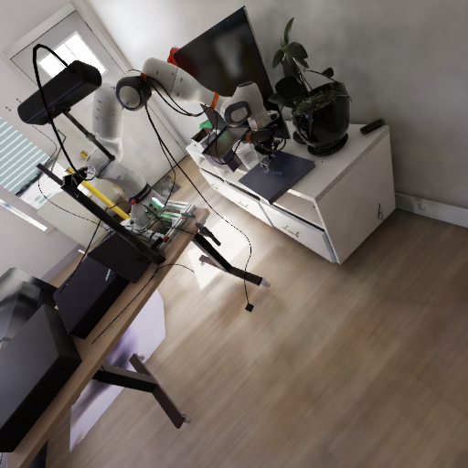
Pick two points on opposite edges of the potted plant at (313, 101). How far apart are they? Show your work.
True size ≈ 41.9 cm
Edges: (276, 52), (341, 138)
Size in pixels = sqrt((341 - 276)^2 + (138 - 52)^2) = 108 px
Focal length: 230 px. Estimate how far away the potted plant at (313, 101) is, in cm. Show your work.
Depth = focal length * true size / size in pixels = 230 * 41.9 / 108 = 89.2 cm
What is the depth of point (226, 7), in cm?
124.5
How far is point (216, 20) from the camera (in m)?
1.367
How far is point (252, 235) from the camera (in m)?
1.890
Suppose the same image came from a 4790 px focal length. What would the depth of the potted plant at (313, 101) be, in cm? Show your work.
Depth = focal length * true size / size in pixels = 4790 * 41.9 / 108 = 1858.3 cm
